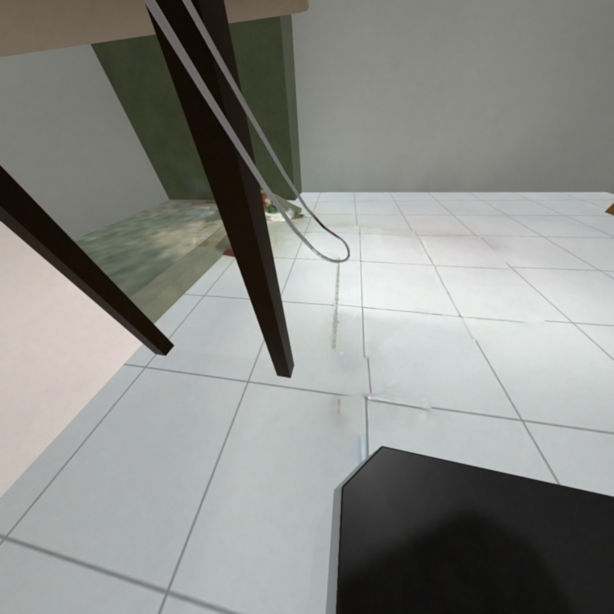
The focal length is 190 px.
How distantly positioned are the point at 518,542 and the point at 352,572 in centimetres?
20.9

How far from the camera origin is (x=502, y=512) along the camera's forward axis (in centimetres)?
24.8

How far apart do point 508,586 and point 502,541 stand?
0.116 feet

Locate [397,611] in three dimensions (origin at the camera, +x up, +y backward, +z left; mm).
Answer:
(-331, -202, -98)

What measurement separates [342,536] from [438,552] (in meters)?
0.116

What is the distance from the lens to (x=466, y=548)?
0.751 ft

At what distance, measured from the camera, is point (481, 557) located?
0.734 feet

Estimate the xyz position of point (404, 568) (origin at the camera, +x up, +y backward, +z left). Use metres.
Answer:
(-0.310, -0.221, -0.116)

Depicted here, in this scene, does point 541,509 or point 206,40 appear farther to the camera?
point 541,509

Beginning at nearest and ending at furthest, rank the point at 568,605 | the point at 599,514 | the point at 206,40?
the point at 206,40 < the point at 568,605 < the point at 599,514

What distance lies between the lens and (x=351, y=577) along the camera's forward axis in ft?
0.717

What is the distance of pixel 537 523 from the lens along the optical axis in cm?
24.0

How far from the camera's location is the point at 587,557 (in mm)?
220

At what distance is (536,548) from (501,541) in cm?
3.8

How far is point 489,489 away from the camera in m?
0.264

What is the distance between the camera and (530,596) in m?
0.204

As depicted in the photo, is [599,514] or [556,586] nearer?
[556,586]

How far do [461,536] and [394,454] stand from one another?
0.326ft

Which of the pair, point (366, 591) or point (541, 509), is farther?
point (541, 509)

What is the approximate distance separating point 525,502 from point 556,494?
0.155 ft

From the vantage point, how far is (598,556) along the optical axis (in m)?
0.221

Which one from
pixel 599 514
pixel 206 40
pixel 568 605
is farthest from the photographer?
pixel 599 514

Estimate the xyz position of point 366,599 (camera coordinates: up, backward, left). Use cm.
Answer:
(-32.7, -20.8, -6.6)
